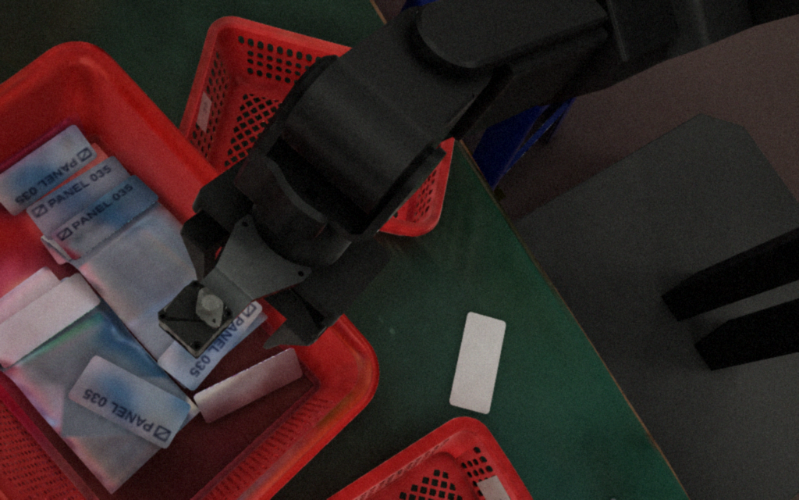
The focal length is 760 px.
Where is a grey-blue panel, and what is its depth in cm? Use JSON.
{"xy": [59, 208], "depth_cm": 62.3}
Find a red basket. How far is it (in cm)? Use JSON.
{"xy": [231, 27], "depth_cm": 64.1}
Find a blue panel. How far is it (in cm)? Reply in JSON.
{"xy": [115, 214], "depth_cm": 61.9}
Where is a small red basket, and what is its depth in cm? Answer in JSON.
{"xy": [456, 442], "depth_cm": 60.7}
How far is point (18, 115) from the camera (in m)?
0.57
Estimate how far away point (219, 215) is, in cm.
40.6
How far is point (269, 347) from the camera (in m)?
0.48
